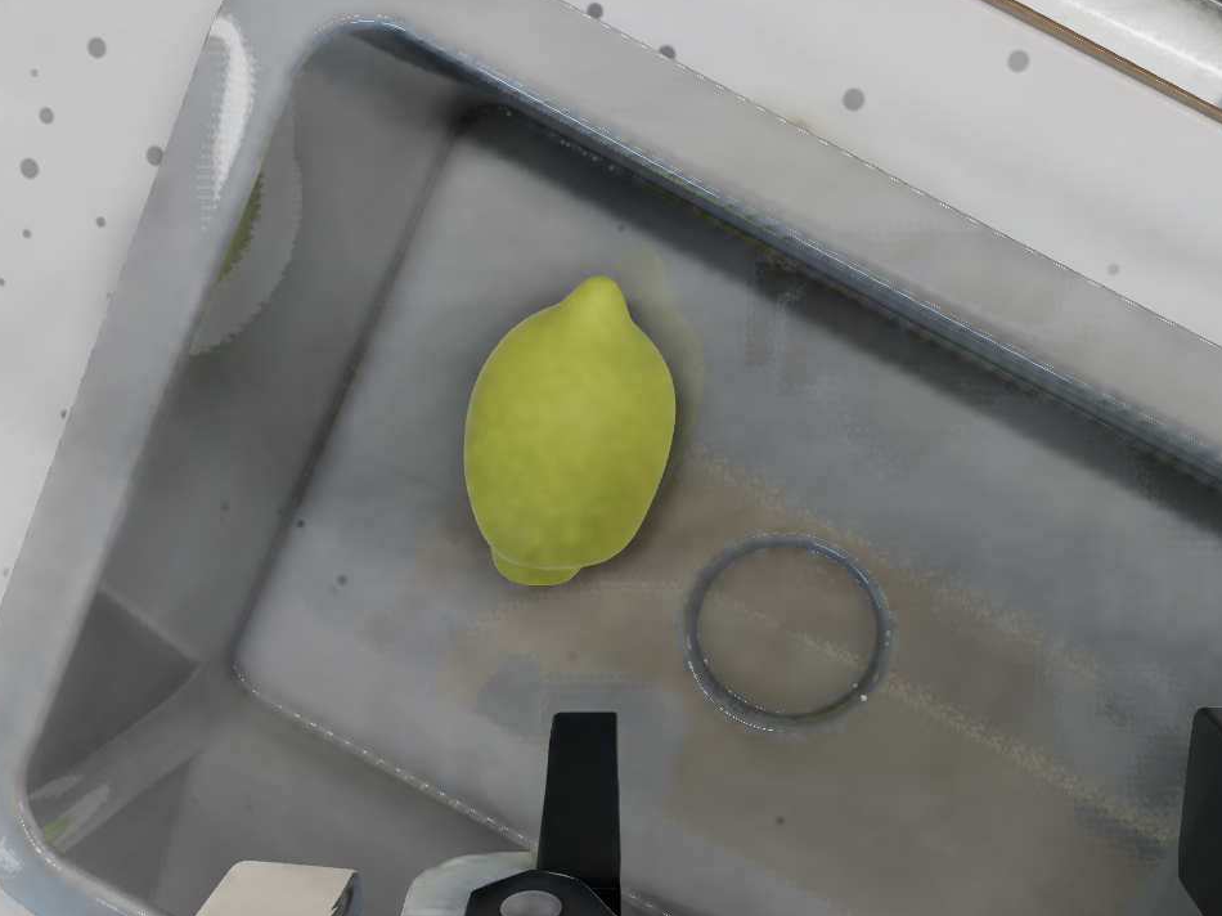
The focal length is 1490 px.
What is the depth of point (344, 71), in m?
0.23
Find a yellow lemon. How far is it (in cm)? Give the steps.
Location: (566, 440)
Edges: (502, 339), (629, 541)
Size in pixels = √((629 − 502)² + (541 − 339)²) = 239 px
Physical size ≈ 4.4 cm
Depth = focal length × physical size / size in pixels = 1490 × 4.4 / 239 = 27.4 cm
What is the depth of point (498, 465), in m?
0.26
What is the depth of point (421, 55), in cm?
23.7
